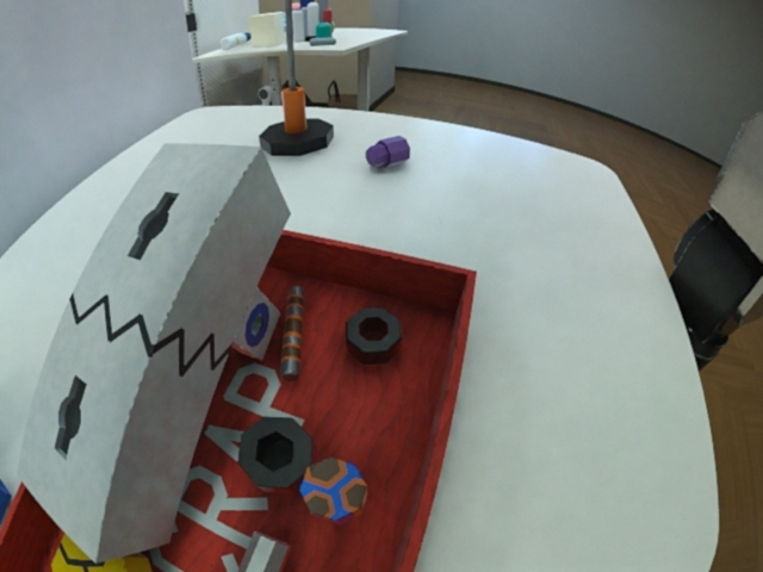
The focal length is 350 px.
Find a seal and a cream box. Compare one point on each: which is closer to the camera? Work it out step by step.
Seal: pixel (385, 318), depth ~ 15.2 cm
Cream box: pixel (271, 23), depth ~ 81.8 cm
Comparison: 15.2 < 81.8
Closer to the camera: seal
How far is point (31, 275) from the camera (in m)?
0.183
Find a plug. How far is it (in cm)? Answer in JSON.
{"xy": [382, 151], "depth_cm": 26.7}
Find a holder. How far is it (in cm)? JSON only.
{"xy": [303, 136], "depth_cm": 29.6}
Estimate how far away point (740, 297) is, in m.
0.138
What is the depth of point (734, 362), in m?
0.964
